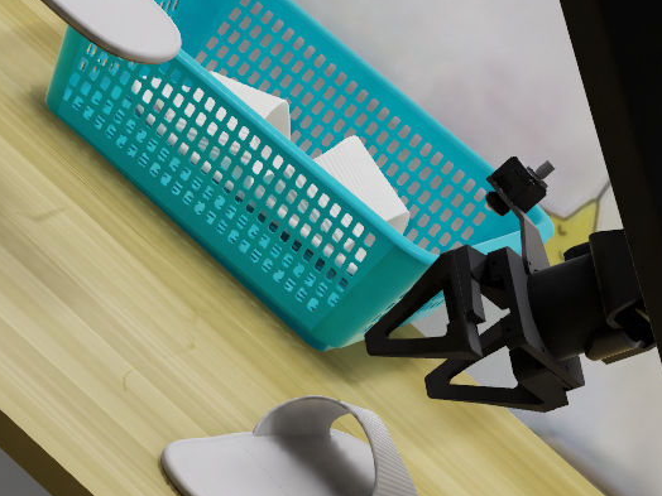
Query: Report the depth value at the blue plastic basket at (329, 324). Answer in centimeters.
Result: 260 centimeters.
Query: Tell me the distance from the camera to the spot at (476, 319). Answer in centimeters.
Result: 234 centimeters.
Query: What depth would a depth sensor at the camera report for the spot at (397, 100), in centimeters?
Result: 279 centimeters.
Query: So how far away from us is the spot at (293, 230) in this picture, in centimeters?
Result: 259 centimeters.
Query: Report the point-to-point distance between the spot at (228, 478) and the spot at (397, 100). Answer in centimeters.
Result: 53 centimeters.
